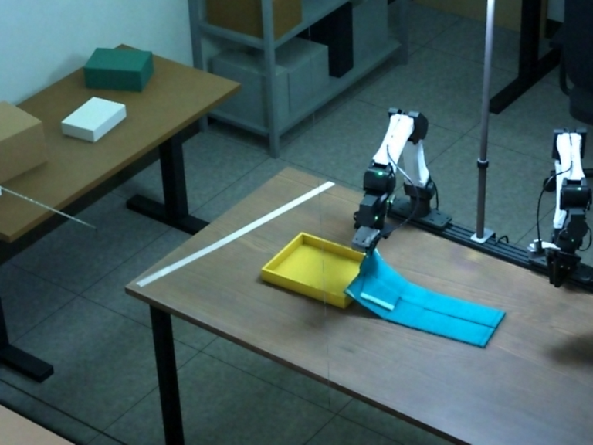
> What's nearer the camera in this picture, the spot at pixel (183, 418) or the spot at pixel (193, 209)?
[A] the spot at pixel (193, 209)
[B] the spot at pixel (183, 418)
[B] the spot at pixel (183, 418)
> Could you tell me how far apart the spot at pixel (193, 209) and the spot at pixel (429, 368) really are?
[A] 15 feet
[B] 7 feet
[B] 7 feet
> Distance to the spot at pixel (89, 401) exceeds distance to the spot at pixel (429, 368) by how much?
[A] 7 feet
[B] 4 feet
[B] 4 feet
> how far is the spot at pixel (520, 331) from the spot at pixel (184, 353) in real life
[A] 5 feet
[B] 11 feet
[A] 5 feet
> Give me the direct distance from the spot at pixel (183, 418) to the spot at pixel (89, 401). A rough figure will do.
1 foot
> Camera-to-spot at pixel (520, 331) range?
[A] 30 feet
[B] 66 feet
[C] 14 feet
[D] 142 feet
[C] 14 feet
